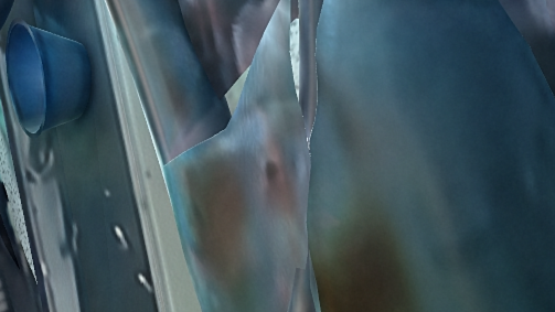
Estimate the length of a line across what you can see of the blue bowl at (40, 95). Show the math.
True size ≈ 16.6 cm
Edges: (43, 30), (55, 126)
Size in pixels = √((55 − 43)² + (126 − 30)²) = 97 px
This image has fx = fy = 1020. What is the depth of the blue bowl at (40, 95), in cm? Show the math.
Distance = focal length × true size ÷ size in pixels = 1020 × 16.6 ÷ 97 = 174.6 cm
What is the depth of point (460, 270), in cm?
18.1
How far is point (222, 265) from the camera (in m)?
0.265
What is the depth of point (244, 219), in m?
0.255
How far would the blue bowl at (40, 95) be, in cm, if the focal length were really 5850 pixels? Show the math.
Distance = focal length × true size ÷ size in pixels = 5850 × 16.6 ÷ 97 = 1001.1 cm
